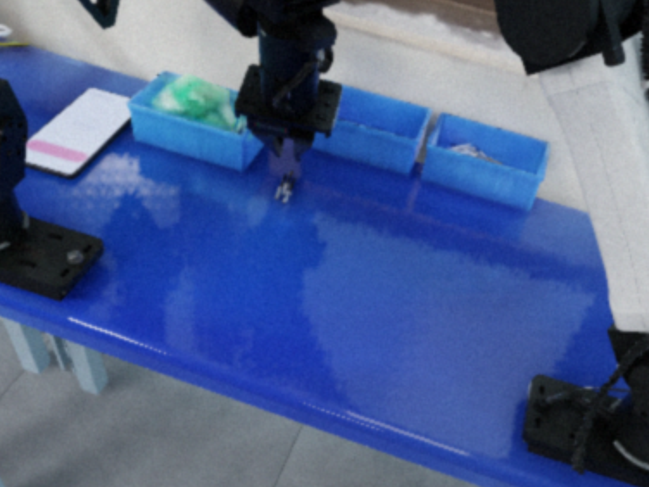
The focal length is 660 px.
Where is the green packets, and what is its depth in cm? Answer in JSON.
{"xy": [213, 104], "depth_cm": 77.0}
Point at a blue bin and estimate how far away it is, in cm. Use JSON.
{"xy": [516, 180], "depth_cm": 77.3}
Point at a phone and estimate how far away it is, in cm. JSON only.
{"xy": [76, 145], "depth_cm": 75.5}
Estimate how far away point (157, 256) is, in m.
0.67
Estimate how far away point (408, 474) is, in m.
1.38
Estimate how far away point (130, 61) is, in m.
0.92
